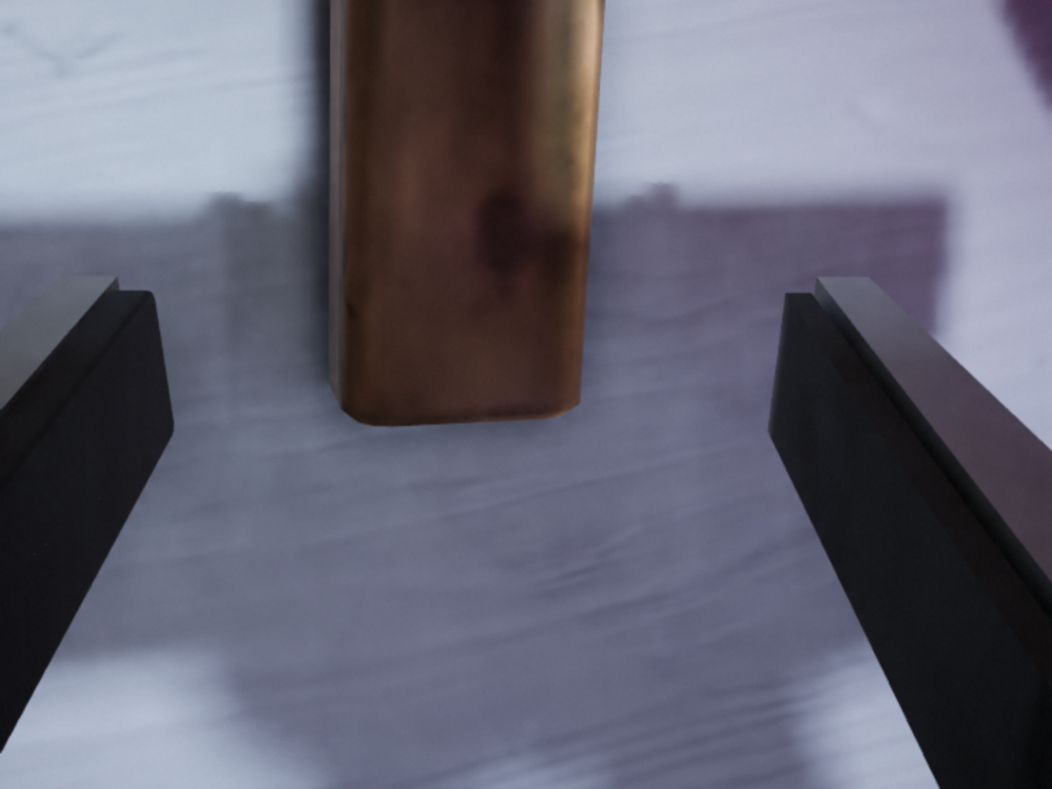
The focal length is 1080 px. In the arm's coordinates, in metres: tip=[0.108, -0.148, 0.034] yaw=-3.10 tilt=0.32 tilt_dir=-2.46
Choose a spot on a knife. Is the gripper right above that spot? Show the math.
Knife: at (429, 310)
Going straight down, the gripper lands at: (381, 271)
Gap right in the image ≈ 0.006 m
Gap up in the image ≈ -0.005 m
Image right, in the arm's axes = (cos(yaw), sin(yaw)) = (cos(-3.10), sin(-3.10)) = (-0.999, -0.042)
Image up, in the arm's axes = (-sin(yaw), cos(yaw)) = (0.042, -0.999)
Move = gap right × image right + gap up × image up = 0.006 × (-0.999, -0.042) + (-0.005) × (0.042, -0.999) = (-0.006, 0.005) m
Target = tip + move = (0.108, -0.148) + (-0.006, 0.005) = (0.102, -0.143) m
Length of the move = √((-0.006)² + 0.005²) = 0.008 m
Lined up (within 0.02 m)? 0.008 < 0.02, so yes
